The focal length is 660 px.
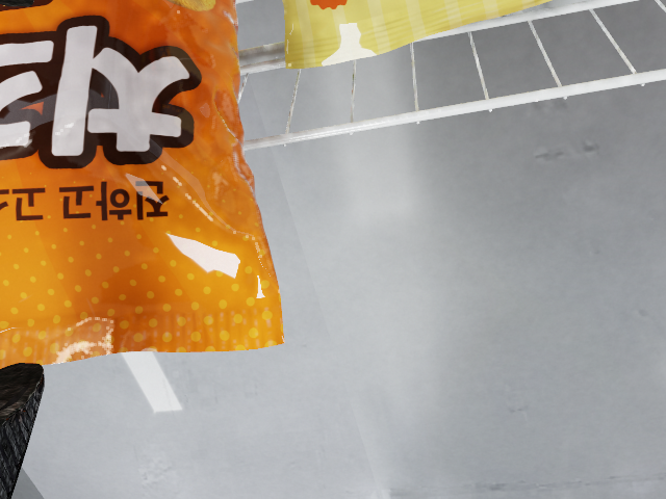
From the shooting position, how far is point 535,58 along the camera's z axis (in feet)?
4.070

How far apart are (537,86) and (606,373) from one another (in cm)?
88.1

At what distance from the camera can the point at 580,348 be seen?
67.36 inches

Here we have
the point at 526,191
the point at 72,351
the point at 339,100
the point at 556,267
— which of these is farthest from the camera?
the point at 556,267

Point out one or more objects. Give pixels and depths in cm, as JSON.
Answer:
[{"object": "snack rack", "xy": [392, 121], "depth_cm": 24.6}]

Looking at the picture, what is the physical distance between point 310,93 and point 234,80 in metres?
1.116

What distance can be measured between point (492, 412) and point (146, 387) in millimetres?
1009

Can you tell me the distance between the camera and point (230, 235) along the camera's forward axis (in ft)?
0.630

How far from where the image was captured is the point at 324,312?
1.685m

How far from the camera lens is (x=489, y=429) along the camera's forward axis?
1.943 m

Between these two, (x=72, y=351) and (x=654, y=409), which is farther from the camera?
(x=654, y=409)

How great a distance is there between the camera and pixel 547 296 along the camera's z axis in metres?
1.607

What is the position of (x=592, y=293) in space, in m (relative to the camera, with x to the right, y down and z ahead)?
(0.630, 0.107, 1.592)

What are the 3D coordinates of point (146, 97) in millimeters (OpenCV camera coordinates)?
(-58, -47, 203)

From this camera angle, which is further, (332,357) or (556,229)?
(332,357)

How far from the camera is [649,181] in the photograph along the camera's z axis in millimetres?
1390

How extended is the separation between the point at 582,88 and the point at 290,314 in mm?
1493

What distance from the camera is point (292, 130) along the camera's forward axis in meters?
1.365
